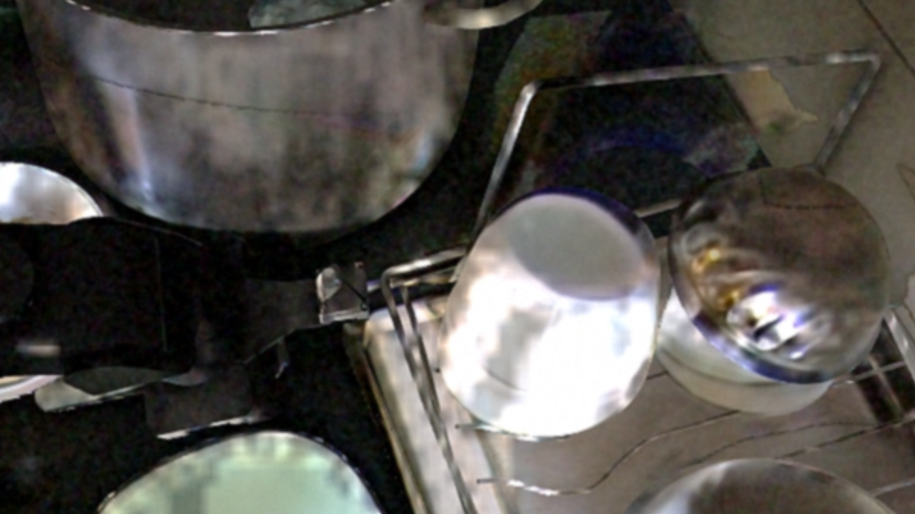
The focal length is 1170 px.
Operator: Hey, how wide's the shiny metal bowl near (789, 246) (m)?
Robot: 0.113m
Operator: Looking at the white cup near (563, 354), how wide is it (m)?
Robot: 0.113m
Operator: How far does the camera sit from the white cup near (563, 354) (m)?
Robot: 0.606m
